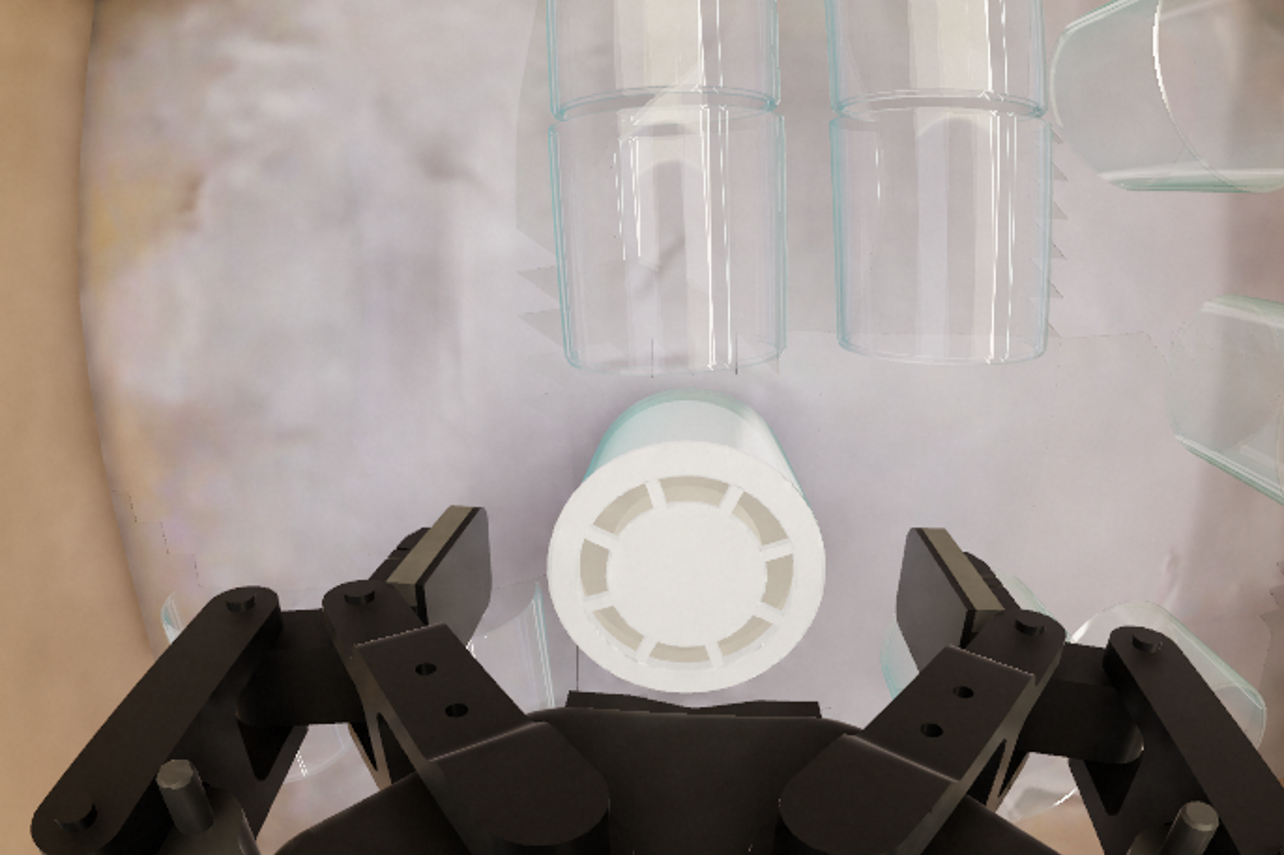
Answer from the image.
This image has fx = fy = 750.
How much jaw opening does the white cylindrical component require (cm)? 5.6
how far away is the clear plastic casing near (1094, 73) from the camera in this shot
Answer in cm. 14.8
